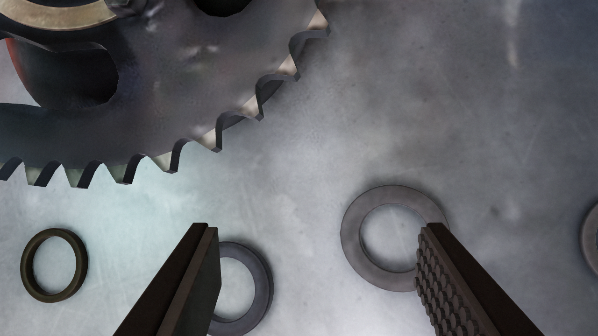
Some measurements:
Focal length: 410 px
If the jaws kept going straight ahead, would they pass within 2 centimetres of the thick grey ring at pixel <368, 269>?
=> no
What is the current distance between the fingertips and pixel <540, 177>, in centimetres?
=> Pixel <540, 177> sits 10.0 centimetres from the gripper's fingertips.
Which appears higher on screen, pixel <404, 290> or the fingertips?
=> The fingertips are higher in the image.
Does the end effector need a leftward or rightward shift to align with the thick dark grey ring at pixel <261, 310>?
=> Relative to the gripper, the thick dark grey ring at pixel <261, 310> is on the left.
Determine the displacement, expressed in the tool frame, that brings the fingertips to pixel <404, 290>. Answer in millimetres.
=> The TCP reaches pixel <404, 290> after a tool-frame translation of 36 millimetres to the right, 34 millimetres down and 25 millimetres forward.
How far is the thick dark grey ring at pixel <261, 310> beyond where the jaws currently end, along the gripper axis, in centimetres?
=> Along the tool axis, the thick dark grey ring at pixel <261, 310> sits beyond the tool tip by 3.2 centimetres.
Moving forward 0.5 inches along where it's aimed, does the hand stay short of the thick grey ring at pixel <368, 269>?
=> yes
